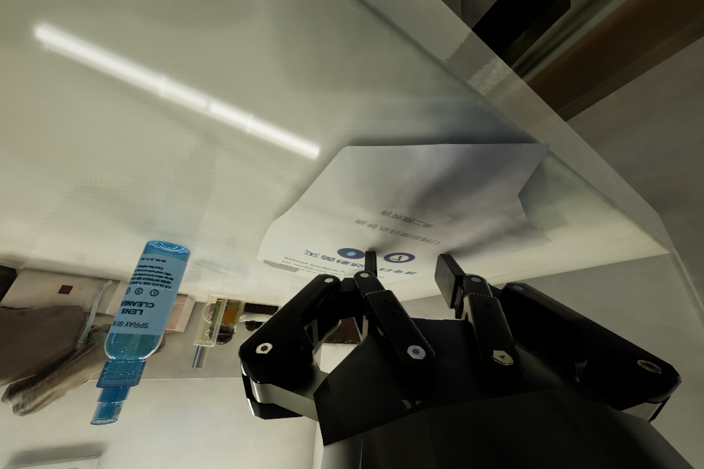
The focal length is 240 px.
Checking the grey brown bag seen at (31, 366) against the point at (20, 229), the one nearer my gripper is the point at (20, 229).
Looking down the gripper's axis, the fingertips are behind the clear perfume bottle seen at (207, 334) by 15 cm.
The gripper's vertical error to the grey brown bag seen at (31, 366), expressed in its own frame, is 15 cm down.
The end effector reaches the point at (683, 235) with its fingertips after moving 20 cm right, 2 cm up and 2 cm forward.
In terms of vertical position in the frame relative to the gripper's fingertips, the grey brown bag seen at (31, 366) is further down.
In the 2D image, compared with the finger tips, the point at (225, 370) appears lower.
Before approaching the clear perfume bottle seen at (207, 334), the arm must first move 29 cm left and 21 cm down.
